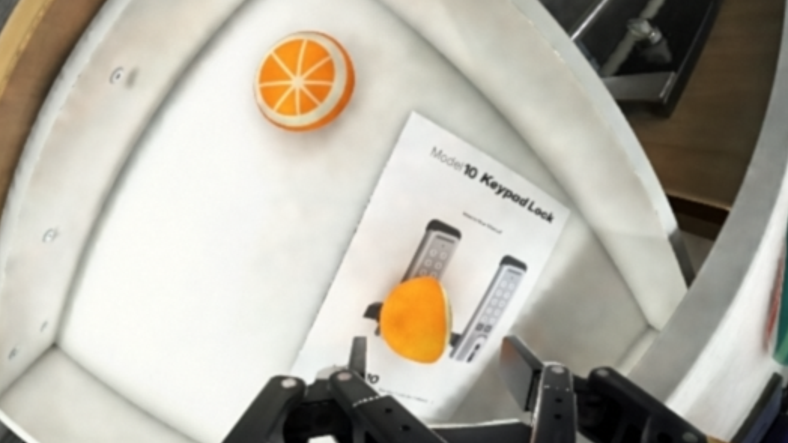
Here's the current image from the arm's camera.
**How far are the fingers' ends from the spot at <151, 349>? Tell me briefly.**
21.4 cm.

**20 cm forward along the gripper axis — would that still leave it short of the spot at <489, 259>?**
No

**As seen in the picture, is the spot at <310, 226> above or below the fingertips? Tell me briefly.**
The spot at <310, 226> appears above the fingertips in the picture.

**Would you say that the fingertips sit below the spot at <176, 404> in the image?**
No.

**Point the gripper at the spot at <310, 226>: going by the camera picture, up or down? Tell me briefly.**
Camera frame says up.

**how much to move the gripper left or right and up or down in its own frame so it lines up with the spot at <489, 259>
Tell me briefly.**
It's 5.5 cm to the right and 2.9 cm up.

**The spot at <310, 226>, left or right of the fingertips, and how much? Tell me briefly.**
About 7.0 cm to the left.

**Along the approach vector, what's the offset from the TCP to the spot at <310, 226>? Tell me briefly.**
I'd say 6.6 cm.

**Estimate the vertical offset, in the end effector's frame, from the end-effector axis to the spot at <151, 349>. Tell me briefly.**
Move 3.5 cm down.

